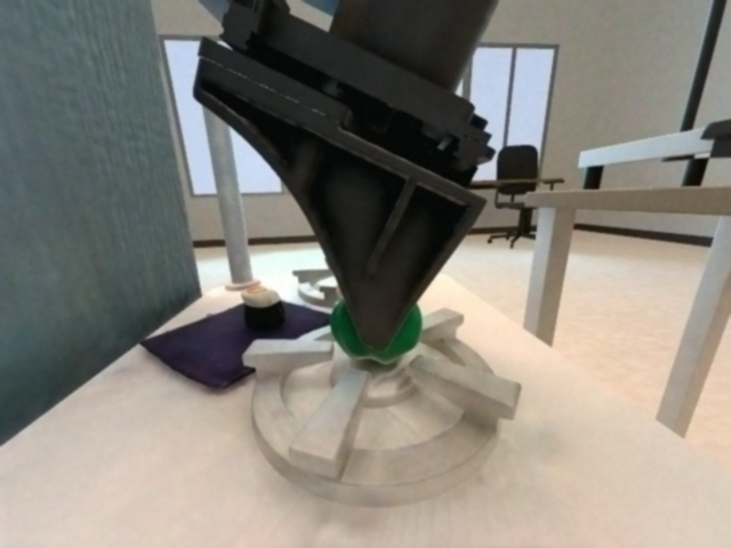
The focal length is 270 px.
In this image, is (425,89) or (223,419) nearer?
(425,89)

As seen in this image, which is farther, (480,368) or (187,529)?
(480,368)

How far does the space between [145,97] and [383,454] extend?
31.6cm

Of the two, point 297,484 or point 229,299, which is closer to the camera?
point 297,484

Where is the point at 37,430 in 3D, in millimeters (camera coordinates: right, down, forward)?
(-156, 74, 128)

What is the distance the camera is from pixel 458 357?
6.35 inches

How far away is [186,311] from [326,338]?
164 mm

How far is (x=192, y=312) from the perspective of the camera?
0.854 ft

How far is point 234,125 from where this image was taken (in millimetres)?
87

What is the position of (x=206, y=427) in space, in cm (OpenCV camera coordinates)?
(-7.5, 7.2, 12.7)

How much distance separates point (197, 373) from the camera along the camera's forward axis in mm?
158

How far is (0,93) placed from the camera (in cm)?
13.2

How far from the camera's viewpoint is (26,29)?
0.143 meters

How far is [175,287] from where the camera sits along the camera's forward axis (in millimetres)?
263

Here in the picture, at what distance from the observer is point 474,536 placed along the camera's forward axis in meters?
0.083

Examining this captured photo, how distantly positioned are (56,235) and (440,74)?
0.721 ft

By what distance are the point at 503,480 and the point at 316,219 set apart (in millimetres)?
118
